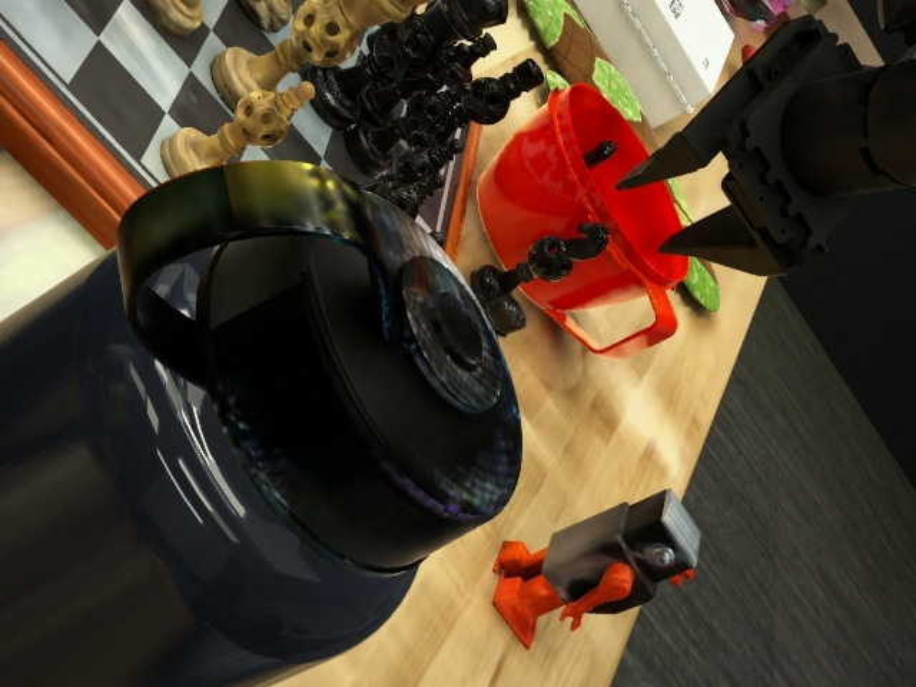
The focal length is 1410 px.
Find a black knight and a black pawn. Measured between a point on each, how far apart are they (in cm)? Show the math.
Black knight: pixel (566, 254), depth ≈ 78.2 cm
Black pawn: pixel (368, 156), depth ≈ 69.7 cm
Difference across the image ≈ 11.3 cm
Depth difference = 78.2 - 69.7 = 8.5 cm
Total distance = sqrt(difference across the image^2 + depth difference^2) = sqrt(11.3^2 + 8.5^2) = 14.1 cm
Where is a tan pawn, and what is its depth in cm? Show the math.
Position in the image: (188, 153)
Opposite edges: (160, 156), (303, 103)
Apparent span = sqrt((303 - 160)^2 + (156 - 103)^2) = 153 px
Actual span ≈ 6.2 cm
Distance from the camera = focal length * actual span / apparent span = 1410 * 6.2 / 153 = 57.1 cm
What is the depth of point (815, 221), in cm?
68.6
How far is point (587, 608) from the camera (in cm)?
64.3
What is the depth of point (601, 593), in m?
0.637
